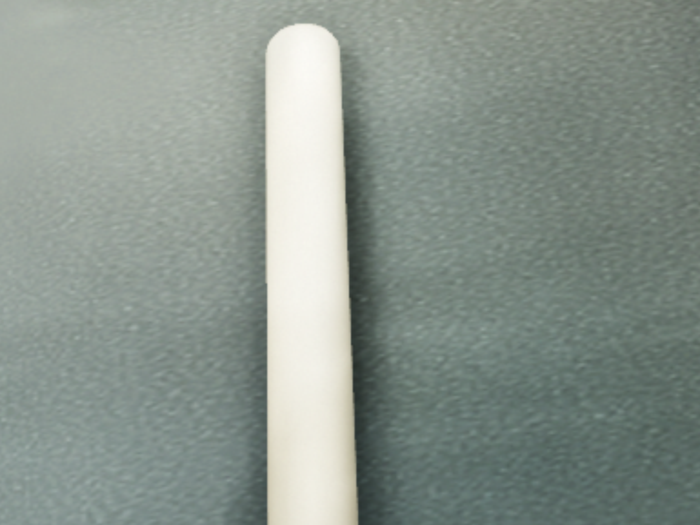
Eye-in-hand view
Operator: What's the camera's distance to the hammer at (319, 371)?
Robot: ~4.0 inches
Operator: Distance, the spot at (442, 386) to the hammer at (319, 371)?
Robot: ~1.3 inches
Operator: I need to know if the spot at (153, 233) is closer than 2.3 inches to the camera.
Robot: no
Operator: What distance separates the spot at (379, 484) from the camera?
Robot: ~4.5 inches
Operator: What is the depth value of the spot at (306, 39)?
Robot: ~4.8 inches
Operator: Give me the range from the camera to the spot at (362, 444).
Robot: ~4.6 inches
Operator: Work out how far the spot at (442, 386) is from the camera's viewpoint.
Robot: ~4.8 inches
